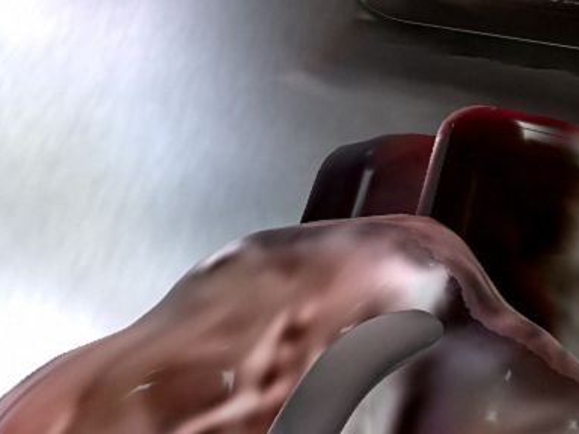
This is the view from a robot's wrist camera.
Depth estimate for the point at (159, 323), please. In m, please. Digits only.
=> 0.181
How far away from the viewer does the point at (282, 330) sit? In m, please. Digits only.
=> 0.153
Tell me how far into the scene the point at (557, 94) sits, measured from the camera. In m, please. Digits only.
=> 0.386
How far back from the lens is the point at (557, 354)? In m, please. Digits only.
=> 0.160
What's the range from the camera to the point at (428, 324)? In m, please. Digits only.
=> 0.136
Estimate, in the real 3D scene, the distance from the point at (557, 94) to the point at (178, 265). In m, please. Digits only.
=> 0.197
Say the depth of the point at (510, 18). In m, please. Digits only.
=> 0.381
